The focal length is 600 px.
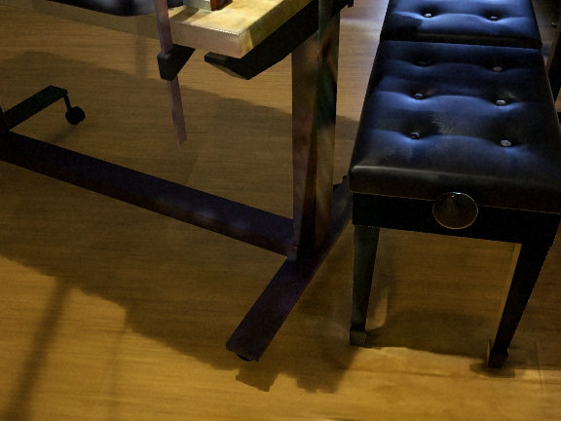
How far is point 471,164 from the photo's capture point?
0.939 metres

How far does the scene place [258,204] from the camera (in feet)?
5.419

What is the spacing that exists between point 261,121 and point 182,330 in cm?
87.0

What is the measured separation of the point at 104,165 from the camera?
5.145ft

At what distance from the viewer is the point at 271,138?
1897 mm

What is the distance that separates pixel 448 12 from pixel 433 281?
0.627 metres

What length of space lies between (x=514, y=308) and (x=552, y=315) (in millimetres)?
283

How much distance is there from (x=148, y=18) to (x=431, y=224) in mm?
550

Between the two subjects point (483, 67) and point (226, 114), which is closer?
point (483, 67)

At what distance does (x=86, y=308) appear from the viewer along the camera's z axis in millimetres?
1394

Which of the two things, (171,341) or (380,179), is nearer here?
(380,179)

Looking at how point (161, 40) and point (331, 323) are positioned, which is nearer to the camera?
point (161, 40)

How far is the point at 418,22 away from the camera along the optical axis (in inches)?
52.67

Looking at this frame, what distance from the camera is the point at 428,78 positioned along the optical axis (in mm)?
1160

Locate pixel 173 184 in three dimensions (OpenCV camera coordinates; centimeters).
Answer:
(-26.3, -6.4, 149.5)

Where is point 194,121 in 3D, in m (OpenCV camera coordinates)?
(-0.284, -0.295, 1.998)

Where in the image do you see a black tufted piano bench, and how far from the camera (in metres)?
(443, 114), 1.052 metres

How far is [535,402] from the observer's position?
1146 millimetres
